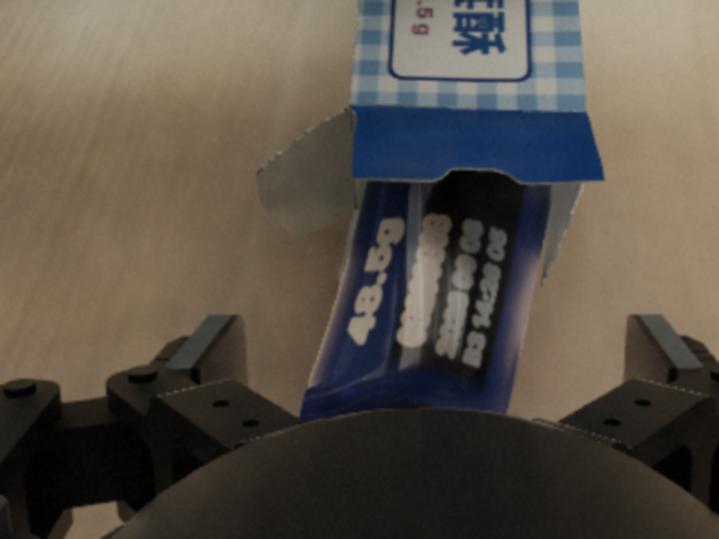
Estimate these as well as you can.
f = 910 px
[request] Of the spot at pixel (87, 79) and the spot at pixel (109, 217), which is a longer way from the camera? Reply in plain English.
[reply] The spot at pixel (87, 79) is the more distant one.
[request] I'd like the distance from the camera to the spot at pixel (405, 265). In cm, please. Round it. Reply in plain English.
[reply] I'd say 19 cm.
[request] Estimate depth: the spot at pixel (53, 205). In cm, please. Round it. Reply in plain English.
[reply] I'd say 28 cm.
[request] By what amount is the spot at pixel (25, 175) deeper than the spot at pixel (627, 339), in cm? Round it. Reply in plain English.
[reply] Roughly 10 cm.
